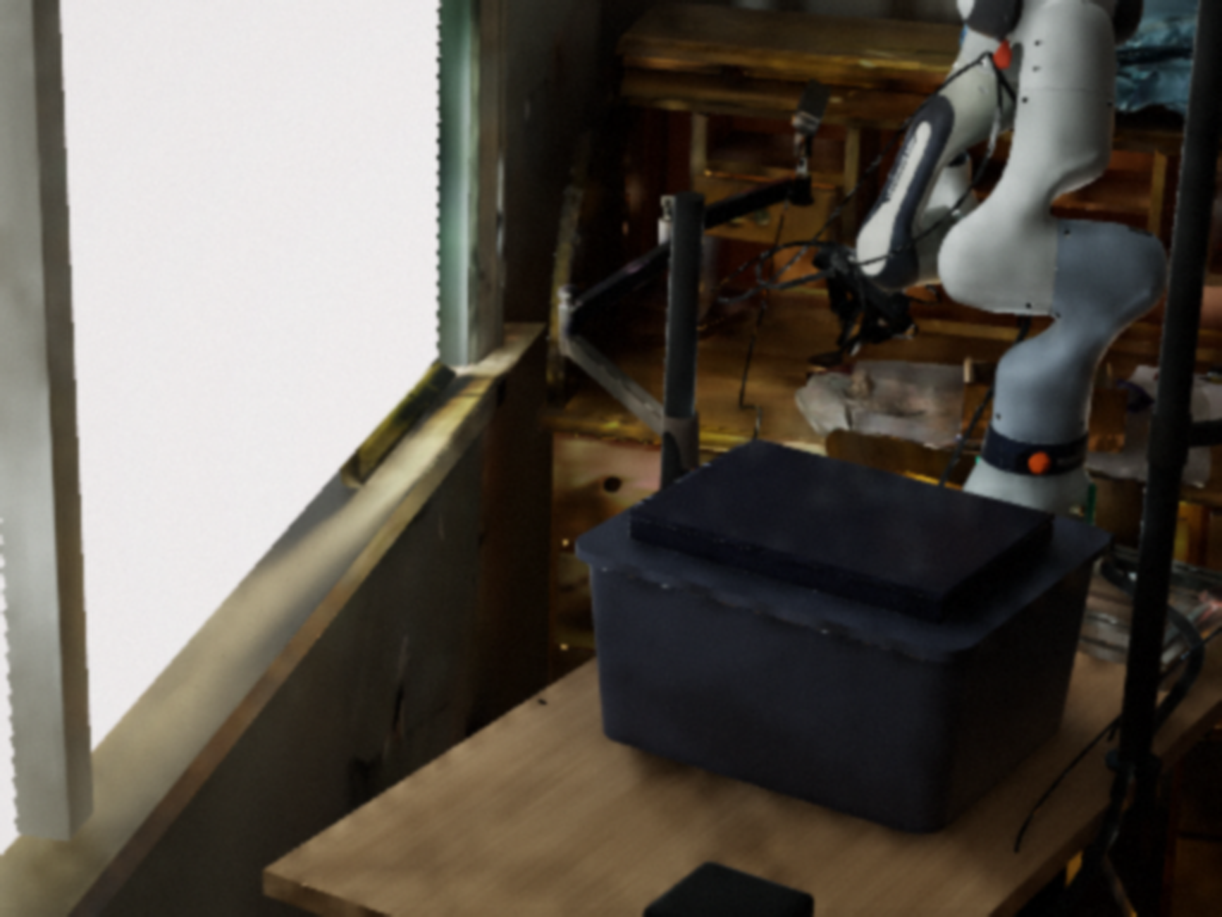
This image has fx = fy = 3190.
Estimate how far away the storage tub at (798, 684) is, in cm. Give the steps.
True size ≈ 51.1 cm
Opposite edges: (592, 586), (1066, 693)
Size in pixels = √((1066 − 592)² + (693 − 586)²) = 486 px
Depth = focal length × true size / size in pixels = 3190 × 51.1 / 486 = 335.4 cm
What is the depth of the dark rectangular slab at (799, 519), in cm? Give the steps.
True size ≈ 36.8 cm
Opposite edges: (671, 487), (1011, 573)
Size in pixels = √((1011 − 671)² + (573 − 487)²) = 351 px
Depth = focal length × true size / size in pixels = 3190 × 36.8 / 351 = 334.5 cm
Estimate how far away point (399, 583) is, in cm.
394.5
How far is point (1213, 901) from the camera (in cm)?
424.9
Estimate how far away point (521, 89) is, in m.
4.242
